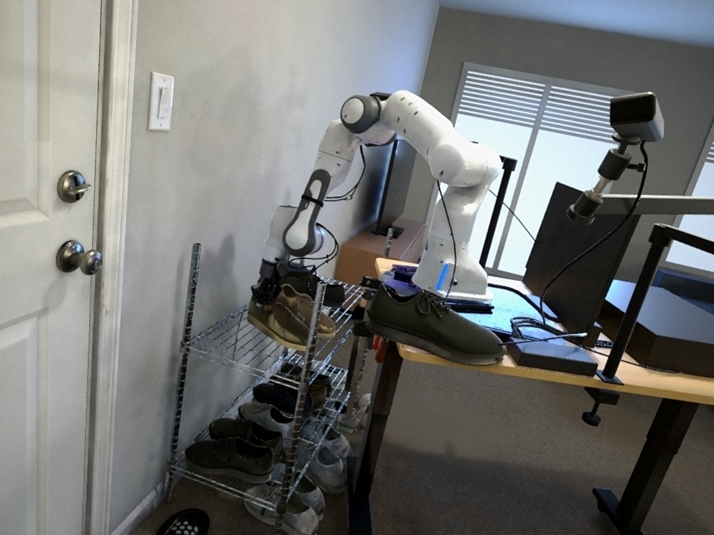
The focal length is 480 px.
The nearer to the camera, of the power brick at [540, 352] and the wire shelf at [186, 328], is the power brick.
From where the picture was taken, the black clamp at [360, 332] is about one hundred twenty-four centimetres away.
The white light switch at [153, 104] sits one hundred six centimetres from the camera.
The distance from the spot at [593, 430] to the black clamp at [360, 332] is one hundred ninety-two centimetres.
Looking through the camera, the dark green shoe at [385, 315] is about one hundred four centimetres away.
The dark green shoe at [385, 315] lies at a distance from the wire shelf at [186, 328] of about sixty-six centimetres.
